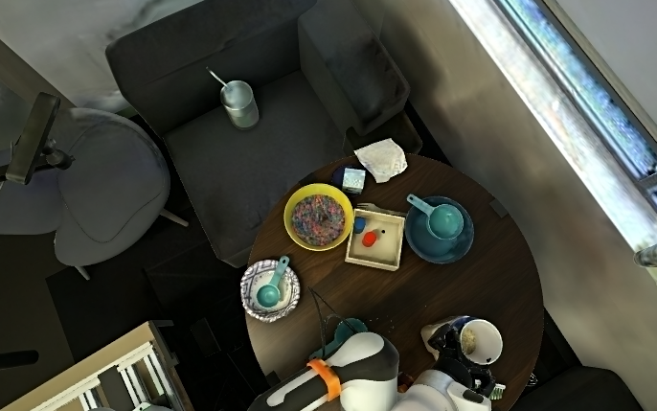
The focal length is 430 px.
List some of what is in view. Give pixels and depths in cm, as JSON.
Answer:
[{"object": "white napkin", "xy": [384, 153], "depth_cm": 119.4}, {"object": "multicoloured granules", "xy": [322, 217], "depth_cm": 112.0}, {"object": "teal scoop", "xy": [267, 298], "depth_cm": 108.2}, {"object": "wooden box", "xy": [377, 255], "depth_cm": 112.1}, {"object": "yellow bowl", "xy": [317, 191], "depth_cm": 112.7}]

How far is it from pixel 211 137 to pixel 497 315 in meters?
1.436

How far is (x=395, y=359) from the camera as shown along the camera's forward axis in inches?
26.67

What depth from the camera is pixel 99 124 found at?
1.889m

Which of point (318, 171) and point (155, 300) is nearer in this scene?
point (318, 171)

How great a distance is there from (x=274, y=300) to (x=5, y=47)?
1.544 meters

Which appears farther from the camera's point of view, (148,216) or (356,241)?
(148,216)

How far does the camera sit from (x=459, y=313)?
43.03 inches

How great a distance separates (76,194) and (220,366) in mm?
983

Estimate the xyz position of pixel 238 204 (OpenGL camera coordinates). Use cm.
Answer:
(-39.8, 0.5, -188.4)

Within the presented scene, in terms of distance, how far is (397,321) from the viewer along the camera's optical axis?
1.083 metres

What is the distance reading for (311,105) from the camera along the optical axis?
2.025 metres

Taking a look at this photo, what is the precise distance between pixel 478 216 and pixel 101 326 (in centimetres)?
187.4

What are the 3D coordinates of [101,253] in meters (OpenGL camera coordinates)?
(-0.938, -0.197, -1.734)

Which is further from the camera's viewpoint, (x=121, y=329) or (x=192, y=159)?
(x=121, y=329)

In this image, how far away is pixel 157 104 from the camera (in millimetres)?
1777

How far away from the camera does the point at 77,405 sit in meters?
1.223

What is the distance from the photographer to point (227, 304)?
6.980 feet
